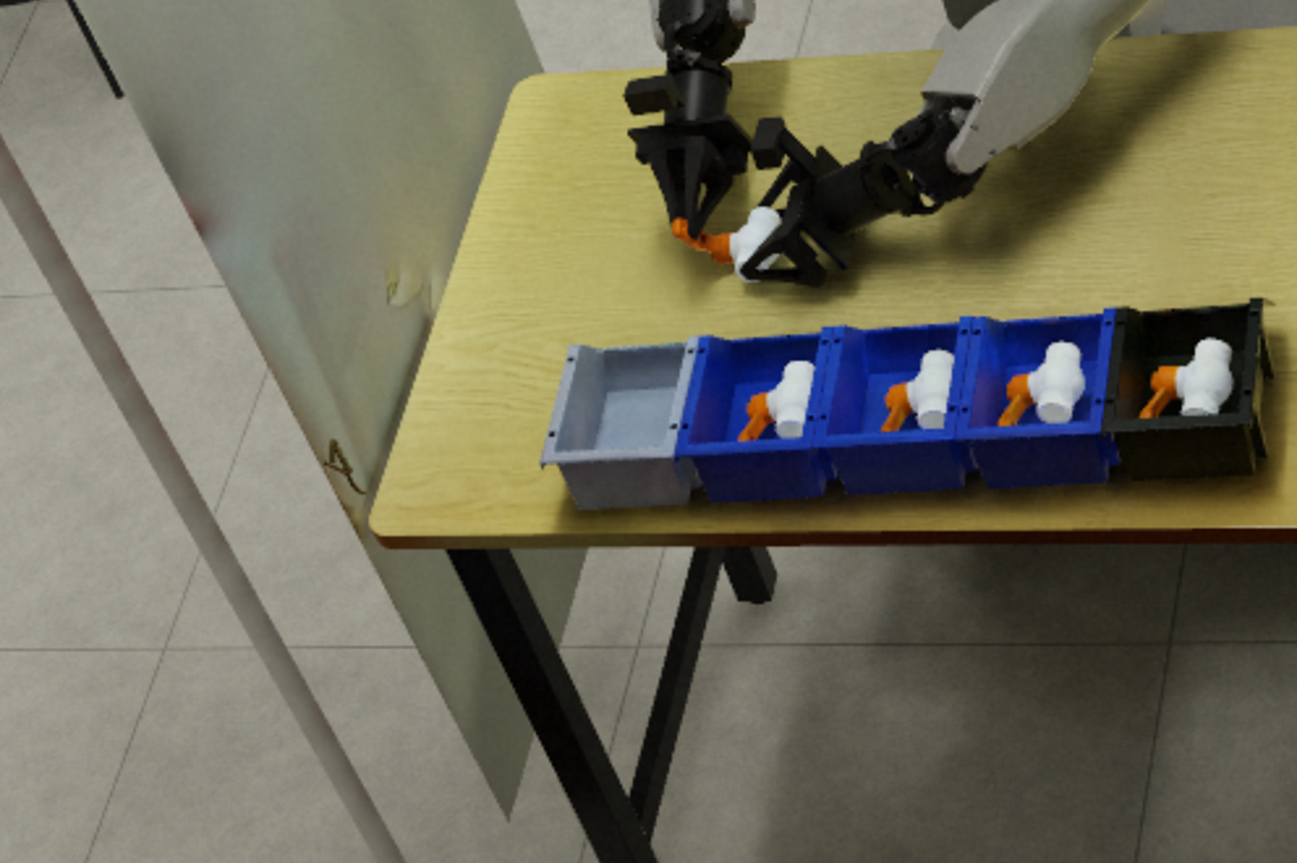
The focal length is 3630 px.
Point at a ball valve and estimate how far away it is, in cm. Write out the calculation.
Location: (1060, 364)
Edge pixels: (1009, 384), (1085, 384)
Size in the image = 1085 - 1009 = 76 px
Actual size ≈ 6.5 cm
Depth = focal length * actual size / size in the image = 3630 * 6.5 / 76 = 310.5 cm
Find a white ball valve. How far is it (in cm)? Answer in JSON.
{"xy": [757, 226], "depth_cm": 331.2}
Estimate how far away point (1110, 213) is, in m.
3.24
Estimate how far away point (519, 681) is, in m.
3.44
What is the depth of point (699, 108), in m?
3.30
